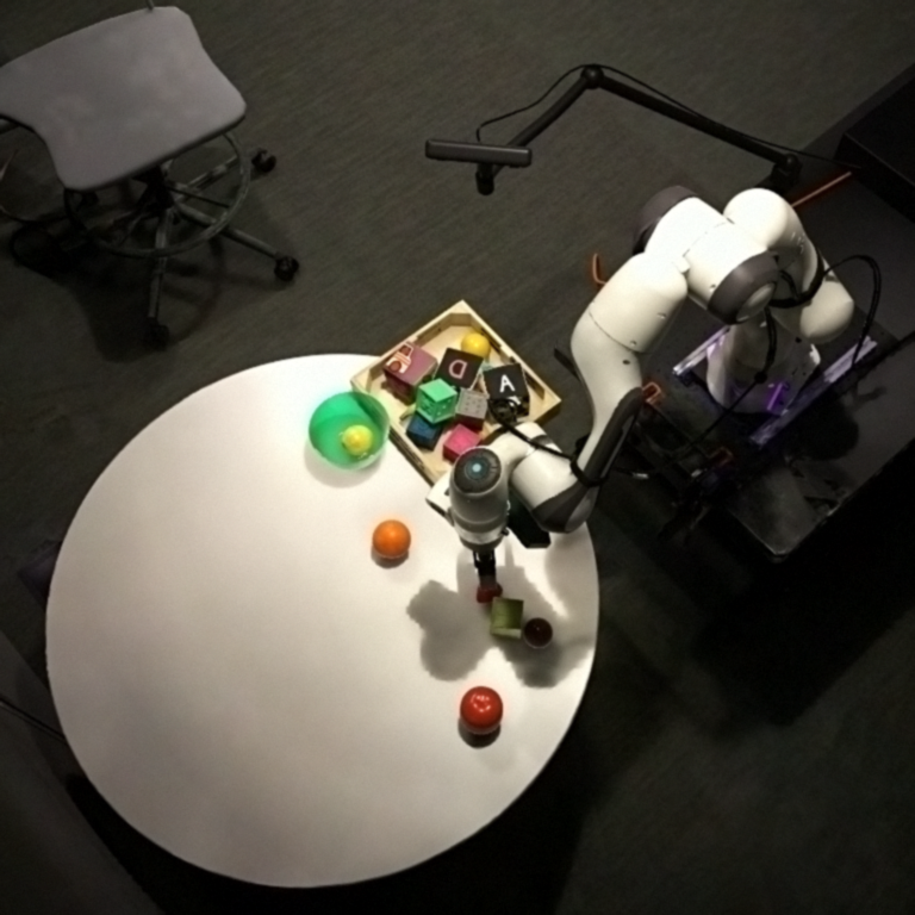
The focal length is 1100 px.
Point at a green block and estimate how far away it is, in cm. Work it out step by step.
Position in the image: (441, 394)
Endpoints: (423, 416), (449, 385)
Size in pixels = √((449 − 423)² + (416 − 385)²) = 40 px
True size ≈ 7.6 cm
Distance from the camera = focal length × true size ÷ size in pixels = 1100 × 7.6 ÷ 40 = 209.0 cm
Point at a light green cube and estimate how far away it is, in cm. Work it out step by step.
Position in the image: (505, 618)
Endpoints: (504, 637), (508, 598)
Size in pixels = √((508 − 504)² + (637 − 598)²) = 39 px
True size ≈ 7.2 cm
Distance from the camera = focal length × true size ÷ size in pixels = 1100 × 7.2 ÷ 39 = 203.1 cm
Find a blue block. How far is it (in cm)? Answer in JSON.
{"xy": [428, 433], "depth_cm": 207.5}
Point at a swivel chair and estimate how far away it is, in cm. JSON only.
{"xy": [138, 94], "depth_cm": 270.8}
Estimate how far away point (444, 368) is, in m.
2.103
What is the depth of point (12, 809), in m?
1.555
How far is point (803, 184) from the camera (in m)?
2.324
